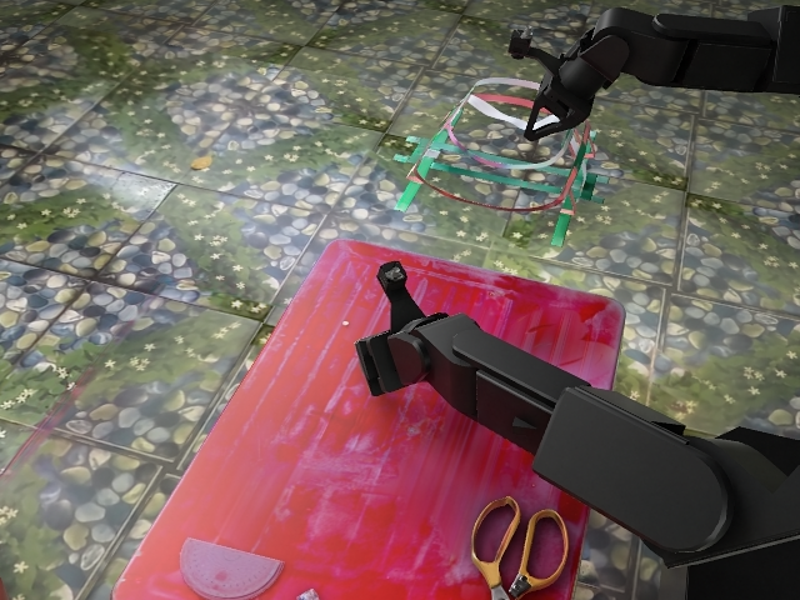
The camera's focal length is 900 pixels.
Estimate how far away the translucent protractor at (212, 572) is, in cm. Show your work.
Physical size: about 9.3 cm
Edge pixels: (180, 564), (268, 586)
Size in pixels = sqrt((268 - 180)^2 + (586 - 564)^2) = 91 px
Distance from the camera = focal length * physical size / size in pixels = 900 * 9.3 / 91 = 92.0 cm
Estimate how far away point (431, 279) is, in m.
1.241
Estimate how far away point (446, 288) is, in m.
1.229
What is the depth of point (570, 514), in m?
0.963
